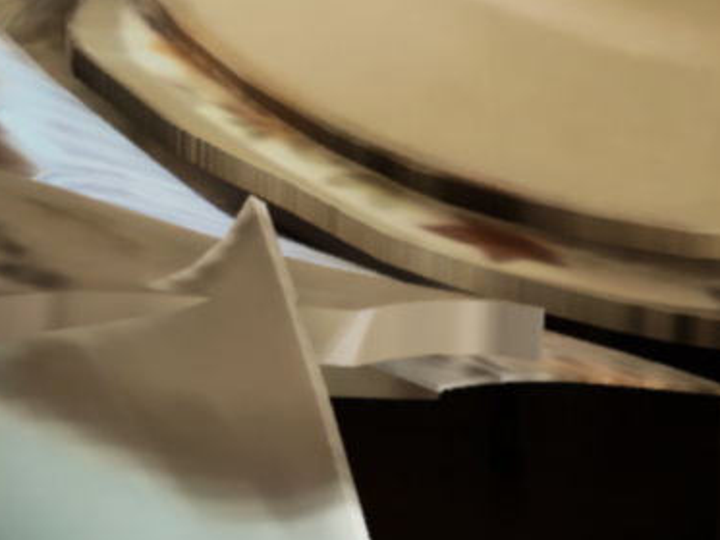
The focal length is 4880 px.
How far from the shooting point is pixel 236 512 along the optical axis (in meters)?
0.512

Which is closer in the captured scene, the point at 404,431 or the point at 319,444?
the point at 319,444

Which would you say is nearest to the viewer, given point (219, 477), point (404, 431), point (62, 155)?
point (219, 477)

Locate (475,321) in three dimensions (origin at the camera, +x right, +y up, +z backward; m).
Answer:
(0.013, -0.006, -0.539)

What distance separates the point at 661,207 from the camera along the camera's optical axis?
608 millimetres

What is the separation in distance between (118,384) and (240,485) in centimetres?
1.7

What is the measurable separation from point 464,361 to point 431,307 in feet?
0.082

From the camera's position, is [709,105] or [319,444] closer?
[319,444]

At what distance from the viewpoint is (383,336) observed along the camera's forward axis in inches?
20.77

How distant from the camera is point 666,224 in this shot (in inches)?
23.82

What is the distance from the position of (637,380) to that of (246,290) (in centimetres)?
6.9

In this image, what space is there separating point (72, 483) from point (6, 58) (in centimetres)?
12.8

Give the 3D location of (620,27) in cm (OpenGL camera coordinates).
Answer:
(3.4, 3.2, -63.8)

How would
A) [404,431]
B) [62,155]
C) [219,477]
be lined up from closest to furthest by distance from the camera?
1. [219,477]
2. [62,155]
3. [404,431]

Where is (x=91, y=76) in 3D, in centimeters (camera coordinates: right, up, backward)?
(-3.5, 2.5, -63.0)

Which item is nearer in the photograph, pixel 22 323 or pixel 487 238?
pixel 22 323

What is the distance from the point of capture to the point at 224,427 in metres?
0.516

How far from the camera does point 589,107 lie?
62.4cm

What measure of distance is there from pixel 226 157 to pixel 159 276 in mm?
94

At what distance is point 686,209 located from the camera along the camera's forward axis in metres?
0.607

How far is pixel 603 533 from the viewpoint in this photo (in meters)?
0.628

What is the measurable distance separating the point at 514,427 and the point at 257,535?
12.5cm

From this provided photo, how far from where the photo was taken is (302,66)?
635 mm
